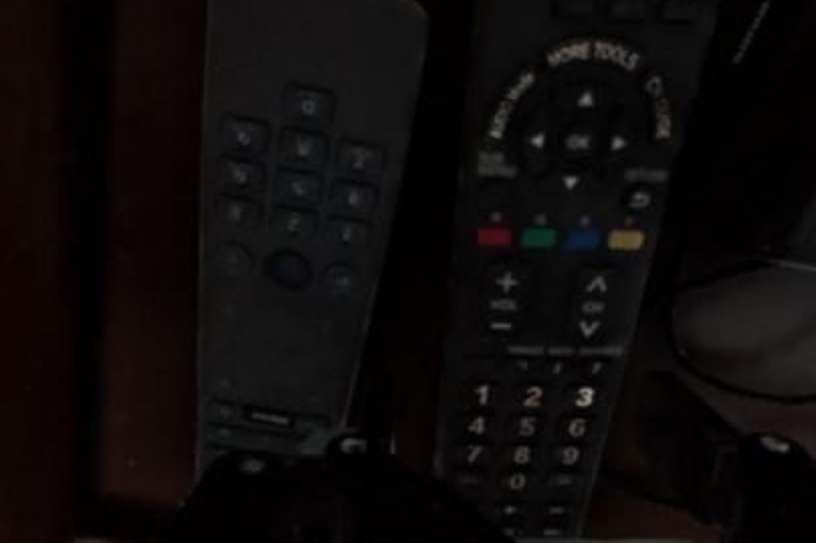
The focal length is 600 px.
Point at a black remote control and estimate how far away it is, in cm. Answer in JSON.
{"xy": [582, 134], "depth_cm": 13.3}
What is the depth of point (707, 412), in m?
0.133
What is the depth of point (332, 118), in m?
0.132
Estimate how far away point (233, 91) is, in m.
0.129
